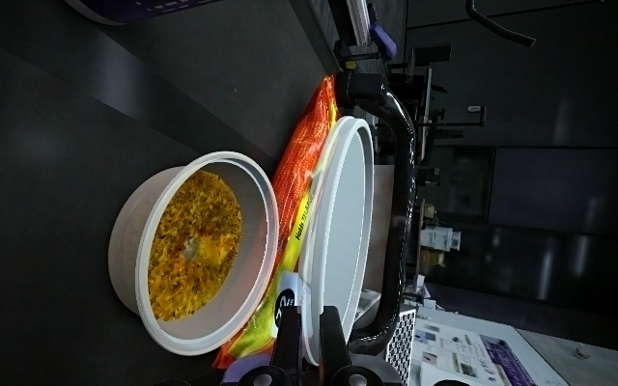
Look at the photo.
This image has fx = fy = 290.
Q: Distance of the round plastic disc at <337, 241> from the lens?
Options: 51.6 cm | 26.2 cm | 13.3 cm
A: 13.3 cm
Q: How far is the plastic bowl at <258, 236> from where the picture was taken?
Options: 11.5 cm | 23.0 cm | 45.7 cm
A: 23.0 cm
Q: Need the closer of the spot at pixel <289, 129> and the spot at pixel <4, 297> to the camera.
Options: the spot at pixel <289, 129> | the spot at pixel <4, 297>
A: the spot at pixel <4, 297>
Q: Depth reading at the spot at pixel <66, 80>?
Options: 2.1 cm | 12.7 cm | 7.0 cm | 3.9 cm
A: 12.7 cm
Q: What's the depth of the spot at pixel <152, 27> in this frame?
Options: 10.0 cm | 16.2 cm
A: 16.2 cm
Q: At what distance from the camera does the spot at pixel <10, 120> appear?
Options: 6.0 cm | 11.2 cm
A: 11.2 cm
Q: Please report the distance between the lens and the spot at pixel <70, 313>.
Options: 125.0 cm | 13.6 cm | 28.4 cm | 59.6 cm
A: 13.6 cm
